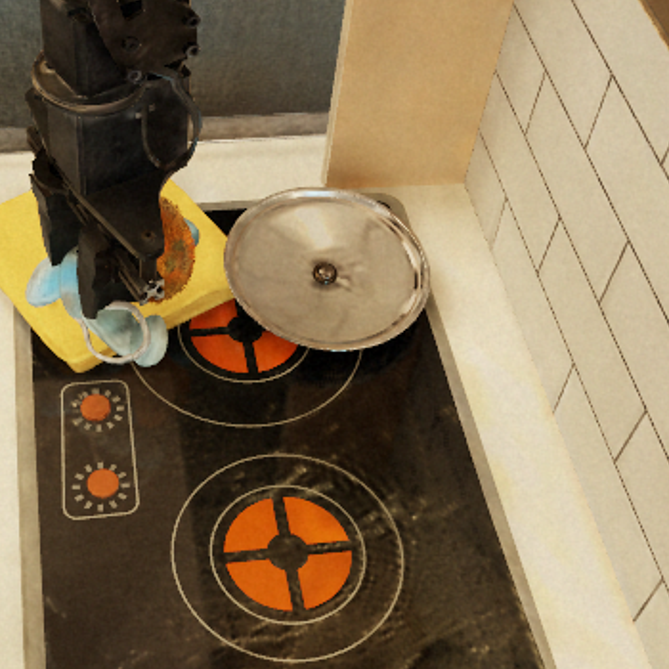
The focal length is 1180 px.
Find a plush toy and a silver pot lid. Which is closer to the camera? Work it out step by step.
Plush toy: pixel (117, 335), depth ≈ 47.9 cm
Silver pot lid: pixel (323, 297), depth ≈ 54.3 cm
Comparison: 47.9 < 54.3
Closer: plush toy
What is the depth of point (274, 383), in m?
0.52
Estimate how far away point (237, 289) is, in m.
0.53
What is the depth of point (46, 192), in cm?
46.6
